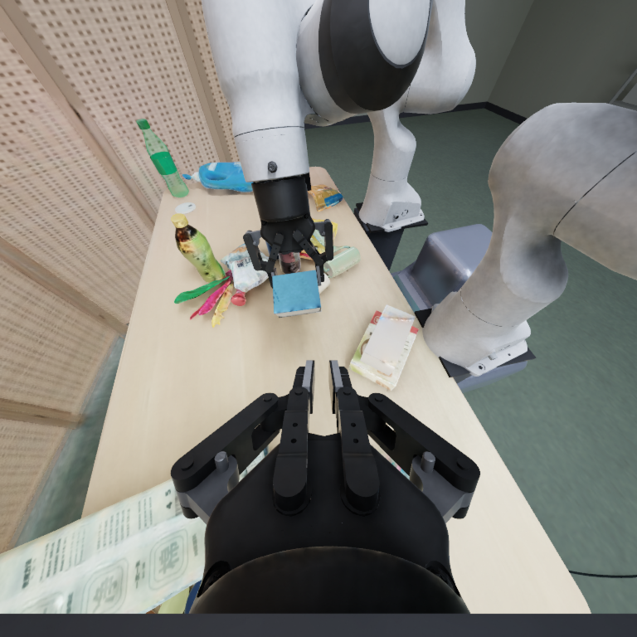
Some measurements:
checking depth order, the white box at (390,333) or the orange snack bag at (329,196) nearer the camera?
The white box

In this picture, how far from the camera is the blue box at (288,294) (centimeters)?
32.6 cm

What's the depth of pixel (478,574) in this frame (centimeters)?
31.0 cm

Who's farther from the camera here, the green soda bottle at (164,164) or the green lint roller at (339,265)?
The green soda bottle

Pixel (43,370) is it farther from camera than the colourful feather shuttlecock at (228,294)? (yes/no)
Yes

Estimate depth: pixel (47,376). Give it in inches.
38.9 in

